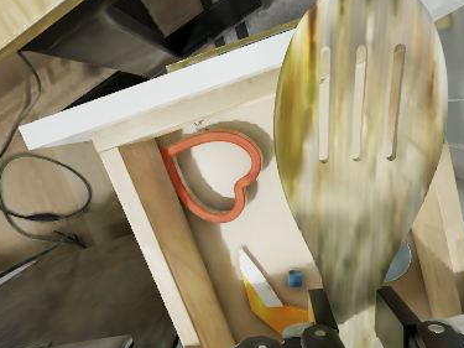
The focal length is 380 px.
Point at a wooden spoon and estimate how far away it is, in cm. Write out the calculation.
Pixel: (353, 203)
Opposite edges: (275, 159), (429, 190)
Apparent span = sqrt((429 - 275)**2 + (190 - 159)**2) = 157 px
Real span ~ 5.9 cm
Depth = focal length * real span / apparent span = 380 * 5.9 / 157 = 14.3 cm
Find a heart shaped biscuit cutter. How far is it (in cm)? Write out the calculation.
Pixel: (197, 209)
Opposite edges: (178, 194), (261, 153)
Apparent span = sqrt((261 - 178)**2 + (194 - 153)**2) = 93 px
Real span ~ 9.9 cm
Depth = focal length * real span / apparent span = 380 * 9.9 / 93 = 40.5 cm
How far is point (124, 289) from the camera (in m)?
0.668
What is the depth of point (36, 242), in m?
1.232
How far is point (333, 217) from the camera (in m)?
0.146
